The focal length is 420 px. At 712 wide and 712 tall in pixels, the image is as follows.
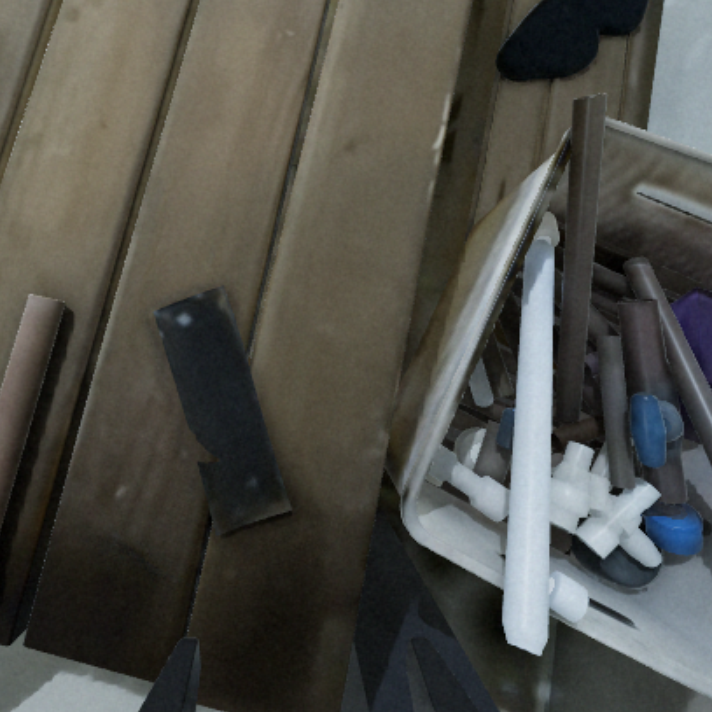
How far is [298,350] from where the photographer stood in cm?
26.7

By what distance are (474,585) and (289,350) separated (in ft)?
3.040

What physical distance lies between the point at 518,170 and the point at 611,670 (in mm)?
800

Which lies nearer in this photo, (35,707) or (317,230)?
(317,230)

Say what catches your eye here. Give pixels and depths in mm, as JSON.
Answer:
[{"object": "white pipe fitting", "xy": [578, 501], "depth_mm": 421}, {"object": "white tube", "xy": [551, 592], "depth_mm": 319}]

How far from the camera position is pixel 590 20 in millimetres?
570

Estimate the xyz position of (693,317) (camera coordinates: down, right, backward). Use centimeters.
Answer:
(-4.5, 31.0, -46.5)

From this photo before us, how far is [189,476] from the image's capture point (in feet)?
0.831

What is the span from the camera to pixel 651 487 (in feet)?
1.454

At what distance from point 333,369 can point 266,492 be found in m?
0.083

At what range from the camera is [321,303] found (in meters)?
0.269

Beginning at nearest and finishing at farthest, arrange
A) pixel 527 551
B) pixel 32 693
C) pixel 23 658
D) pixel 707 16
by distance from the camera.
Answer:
pixel 527 551
pixel 32 693
pixel 23 658
pixel 707 16

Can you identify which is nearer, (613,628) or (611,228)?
(613,628)

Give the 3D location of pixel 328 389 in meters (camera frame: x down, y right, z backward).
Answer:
(0.018, -0.021, -0.270)

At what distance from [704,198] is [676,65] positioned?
2.138ft

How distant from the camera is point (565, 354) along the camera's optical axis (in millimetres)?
436

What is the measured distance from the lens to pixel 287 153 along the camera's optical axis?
0.859 feet

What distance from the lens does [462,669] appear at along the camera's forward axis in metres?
0.524
